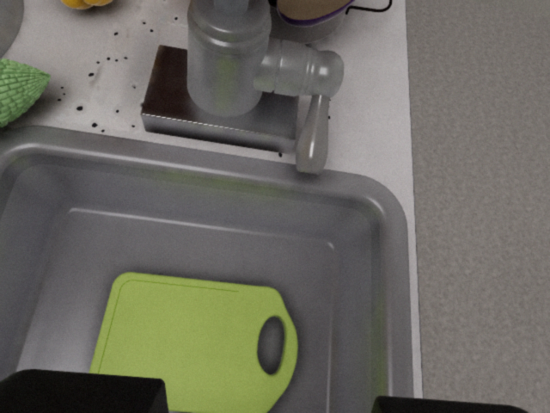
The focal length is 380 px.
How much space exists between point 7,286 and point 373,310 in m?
0.200

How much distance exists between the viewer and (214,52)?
0.542 feet

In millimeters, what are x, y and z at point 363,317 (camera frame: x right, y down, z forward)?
(50, 63, 217)

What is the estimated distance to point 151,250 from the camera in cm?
25.5

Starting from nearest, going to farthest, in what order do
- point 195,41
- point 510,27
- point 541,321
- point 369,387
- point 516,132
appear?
point 195,41 → point 369,387 → point 541,321 → point 516,132 → point 510,27

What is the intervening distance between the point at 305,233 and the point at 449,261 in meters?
0.601

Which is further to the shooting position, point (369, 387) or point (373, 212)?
point (373, 212)

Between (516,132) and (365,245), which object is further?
(516,132)

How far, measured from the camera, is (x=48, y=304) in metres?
0.235

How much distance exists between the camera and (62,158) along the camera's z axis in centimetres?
20.4

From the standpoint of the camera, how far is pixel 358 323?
8.74 inches

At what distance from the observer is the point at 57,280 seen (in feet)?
0.789

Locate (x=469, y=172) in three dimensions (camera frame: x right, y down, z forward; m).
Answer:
(0.434, -0.076, 0.853)

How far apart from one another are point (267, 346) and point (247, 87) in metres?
0.159

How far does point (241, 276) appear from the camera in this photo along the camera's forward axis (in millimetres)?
258

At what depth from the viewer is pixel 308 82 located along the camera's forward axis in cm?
18.7

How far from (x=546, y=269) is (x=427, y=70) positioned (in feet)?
1.718
